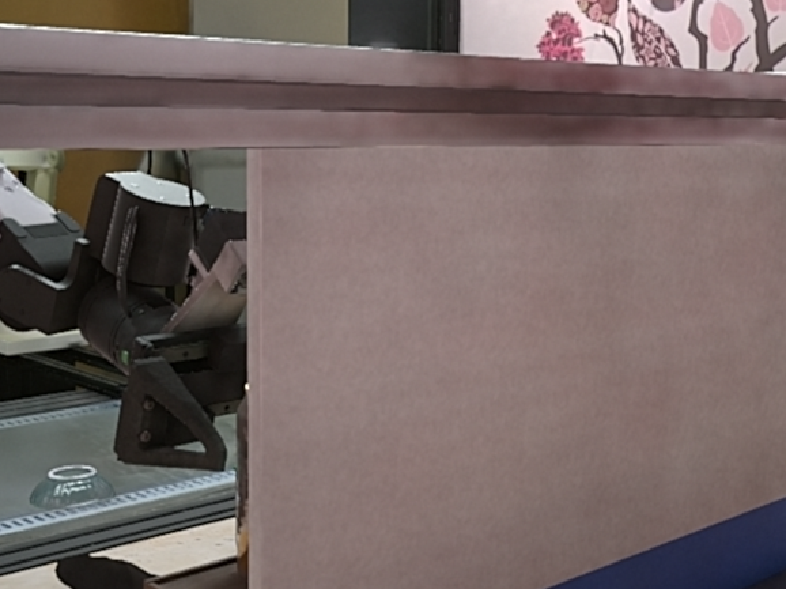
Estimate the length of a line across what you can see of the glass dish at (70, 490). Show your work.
Real size ≈ 7.3 cm
Edge pixels: (35, 488), (112, 488)
Size in the image = 112 - 35 = 77 px
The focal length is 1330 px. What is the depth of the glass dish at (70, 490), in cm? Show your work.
Depth = focal length × real size / size in the image = 1330 × 7.3 / 77 = 126.1 cm
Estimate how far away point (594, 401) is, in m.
0.882
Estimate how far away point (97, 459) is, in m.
1.489
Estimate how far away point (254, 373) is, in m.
0.684
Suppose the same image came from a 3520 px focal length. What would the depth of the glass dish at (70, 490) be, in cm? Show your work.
Depth = focal length × real size / size in the image = 3520 × 7.3 / 77 = 333.7 cm
